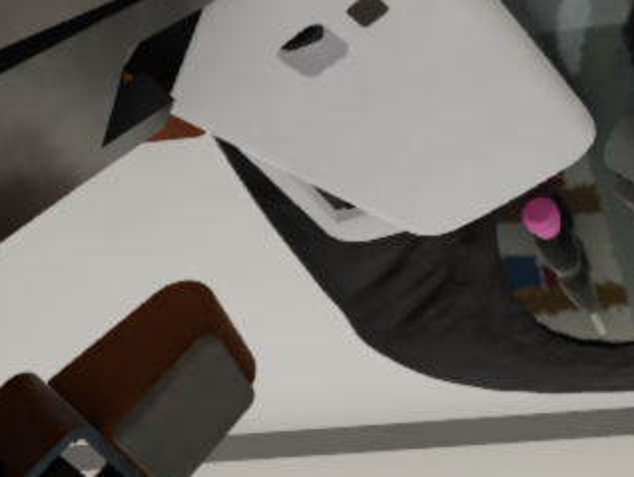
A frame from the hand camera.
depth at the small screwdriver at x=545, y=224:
21.6 centimetres
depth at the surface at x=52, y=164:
7.0 centimetres
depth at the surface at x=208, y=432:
13.0 centimetres
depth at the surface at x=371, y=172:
17.0 centimetres
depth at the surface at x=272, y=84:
13.3 centimetres
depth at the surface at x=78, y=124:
6.8 centimetres
